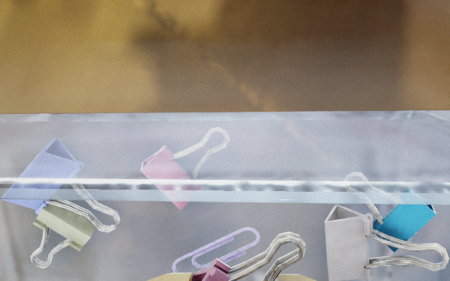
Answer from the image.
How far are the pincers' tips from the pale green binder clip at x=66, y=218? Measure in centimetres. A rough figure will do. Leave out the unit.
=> 6
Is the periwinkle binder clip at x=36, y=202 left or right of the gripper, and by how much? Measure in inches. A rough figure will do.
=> left by 2
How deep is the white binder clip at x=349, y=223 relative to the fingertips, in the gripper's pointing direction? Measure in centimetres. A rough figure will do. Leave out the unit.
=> 3
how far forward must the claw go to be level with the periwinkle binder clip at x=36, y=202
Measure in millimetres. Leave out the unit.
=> 35
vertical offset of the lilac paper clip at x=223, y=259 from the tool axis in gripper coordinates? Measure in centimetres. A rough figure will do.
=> down by 2
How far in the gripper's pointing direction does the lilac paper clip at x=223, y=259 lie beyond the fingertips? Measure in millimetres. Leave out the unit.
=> 35
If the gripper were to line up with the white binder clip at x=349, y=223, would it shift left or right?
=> right
